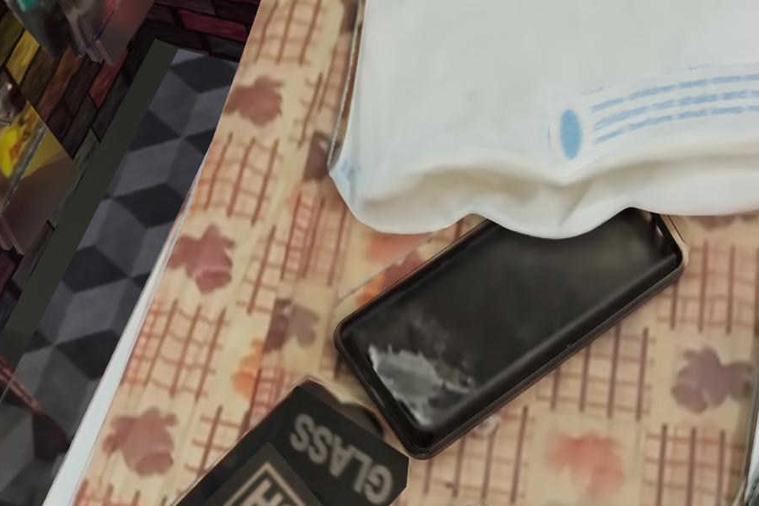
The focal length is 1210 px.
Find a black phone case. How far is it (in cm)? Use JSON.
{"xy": [449, 384], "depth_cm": 60.6}
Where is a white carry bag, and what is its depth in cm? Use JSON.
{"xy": [539, 38], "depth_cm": 66.6}
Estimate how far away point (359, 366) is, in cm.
60.9
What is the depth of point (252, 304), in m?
0.635
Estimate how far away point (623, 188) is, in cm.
63.6
